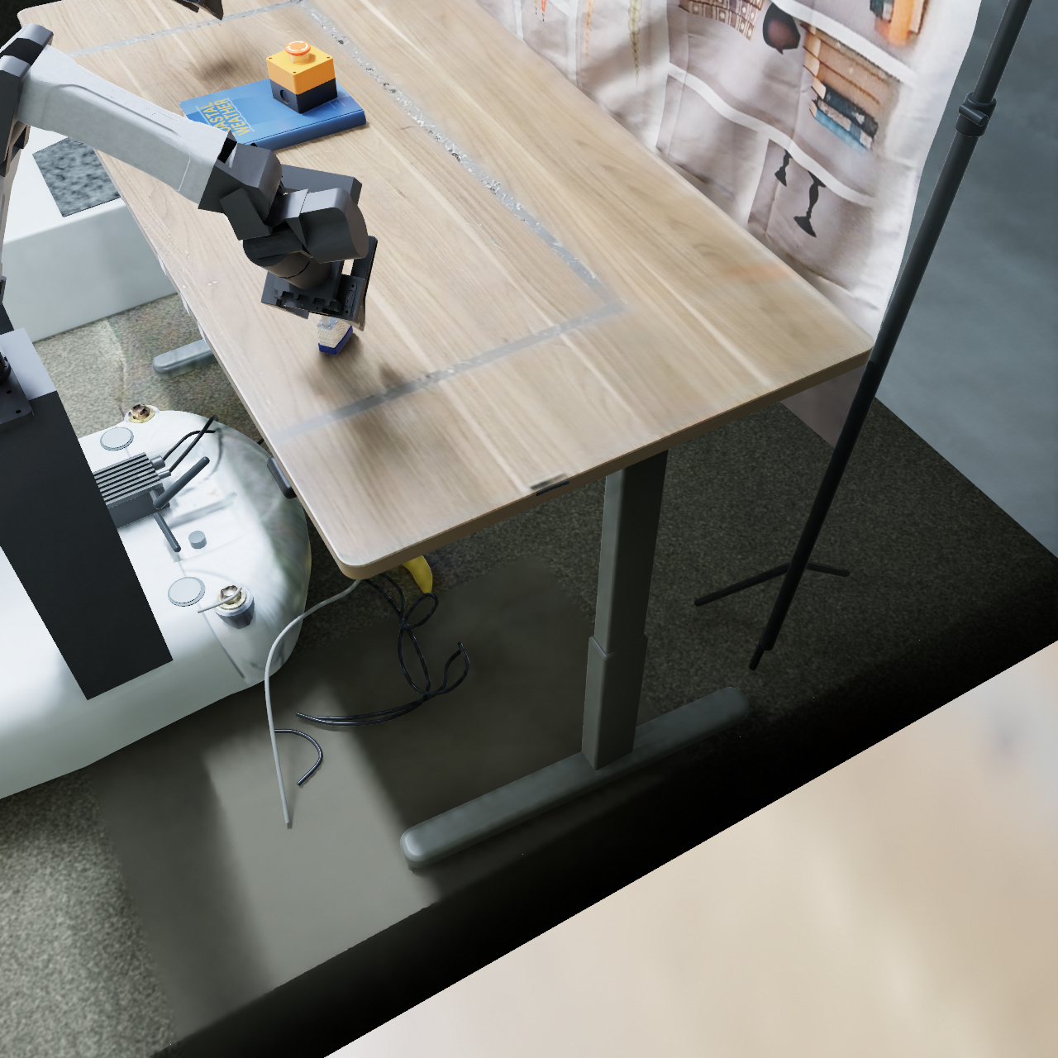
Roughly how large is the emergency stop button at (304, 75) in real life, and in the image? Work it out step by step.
Real span ≈ 10.1 cm
Edges: (270, 82), (334, 70)
Apparent span = sqrt((334 - 270)^2 + (82 - 70)^2) = 65 px
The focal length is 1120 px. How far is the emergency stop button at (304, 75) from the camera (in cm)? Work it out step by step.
Depth = focal length * real span / apparent span = 1120 * 10.1 / 65 = 174.0 cm
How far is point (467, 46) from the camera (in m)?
1.904
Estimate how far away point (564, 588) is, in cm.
222.5
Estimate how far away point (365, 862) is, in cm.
185.3
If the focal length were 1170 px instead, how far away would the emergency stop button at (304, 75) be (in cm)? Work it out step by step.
Depth = focal length * real span / apparent span = 1170 * 10.1 / 65 = 181.8 cm
